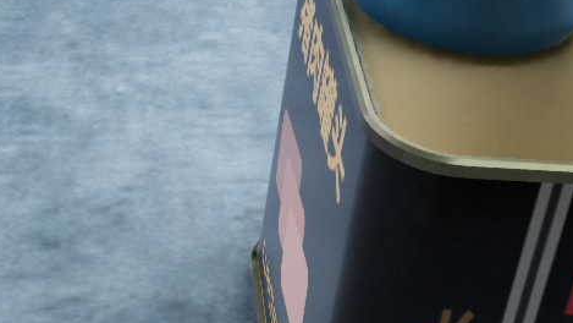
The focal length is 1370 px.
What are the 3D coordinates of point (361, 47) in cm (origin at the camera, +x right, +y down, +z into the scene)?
(1.2, -1.8, 21.3)

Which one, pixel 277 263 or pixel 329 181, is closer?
pixel 329 181

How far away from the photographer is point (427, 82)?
0.206 metres

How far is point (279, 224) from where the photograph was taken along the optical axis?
27.0cm

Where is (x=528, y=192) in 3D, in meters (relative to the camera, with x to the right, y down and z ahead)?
(0.033, 0.004, 0.189)

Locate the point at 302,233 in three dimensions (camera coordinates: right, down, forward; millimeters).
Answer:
(3, 13, 243)

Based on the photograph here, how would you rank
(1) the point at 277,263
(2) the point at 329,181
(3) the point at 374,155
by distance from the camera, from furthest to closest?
(1) the point at 277,263 → (2) the point at 329,181 → (3) the point at 374,155

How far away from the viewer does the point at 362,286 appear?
20.3cm

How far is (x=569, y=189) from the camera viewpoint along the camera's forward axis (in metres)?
0.189

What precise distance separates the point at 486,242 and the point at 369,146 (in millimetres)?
21

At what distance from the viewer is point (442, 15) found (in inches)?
8.22

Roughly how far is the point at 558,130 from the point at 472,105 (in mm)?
13

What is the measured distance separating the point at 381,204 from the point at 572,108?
34mm

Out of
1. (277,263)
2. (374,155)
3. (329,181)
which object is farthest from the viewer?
(277,263)

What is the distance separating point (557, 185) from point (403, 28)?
39mm

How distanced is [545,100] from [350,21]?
0.114 feet

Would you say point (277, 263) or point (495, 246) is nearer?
point (495, 246)

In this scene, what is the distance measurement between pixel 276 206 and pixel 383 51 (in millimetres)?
69

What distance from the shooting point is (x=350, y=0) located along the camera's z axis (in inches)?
8.90

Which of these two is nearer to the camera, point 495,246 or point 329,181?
point 495,246

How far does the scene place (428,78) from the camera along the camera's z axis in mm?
207

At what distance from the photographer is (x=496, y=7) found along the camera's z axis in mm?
207

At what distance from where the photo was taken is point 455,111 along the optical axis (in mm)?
200
